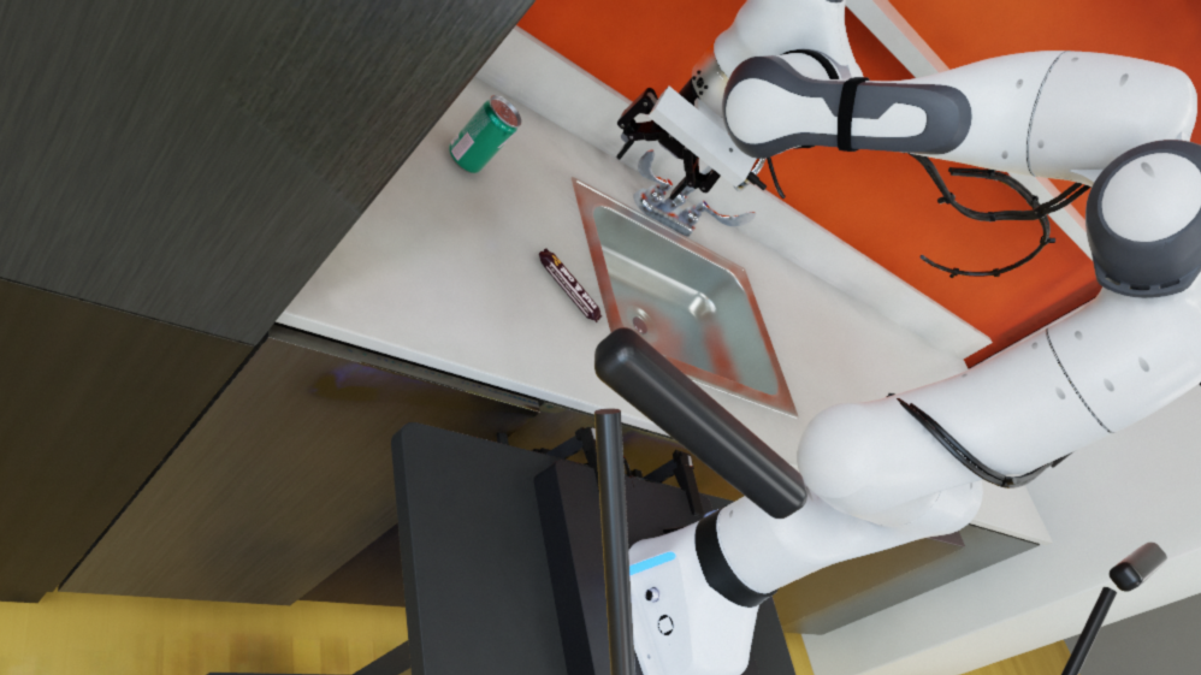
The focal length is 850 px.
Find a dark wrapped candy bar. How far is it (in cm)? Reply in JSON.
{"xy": [574, 290], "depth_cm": 124.4}
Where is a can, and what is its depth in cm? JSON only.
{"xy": [483, 143], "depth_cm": 118.5}
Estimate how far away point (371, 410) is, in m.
1.046
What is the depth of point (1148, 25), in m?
1.608
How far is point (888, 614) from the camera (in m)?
2.654
